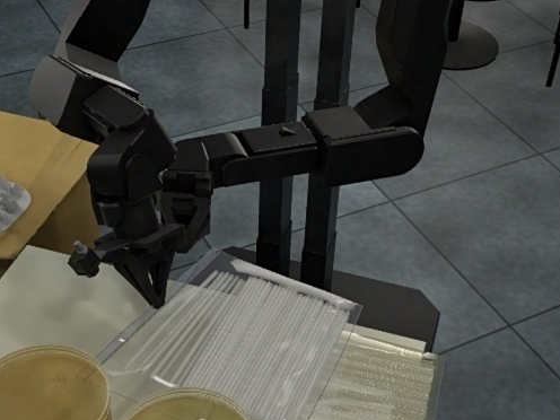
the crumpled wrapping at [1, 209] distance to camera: 6 ft
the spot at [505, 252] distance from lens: 9 ft
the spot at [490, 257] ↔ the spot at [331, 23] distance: 5 ft
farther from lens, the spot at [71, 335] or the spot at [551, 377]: The spot at [551, 377]
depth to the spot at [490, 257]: 9 ft
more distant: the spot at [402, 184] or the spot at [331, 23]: The spot at [402, 184]
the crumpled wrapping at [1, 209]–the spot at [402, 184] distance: 5 ft
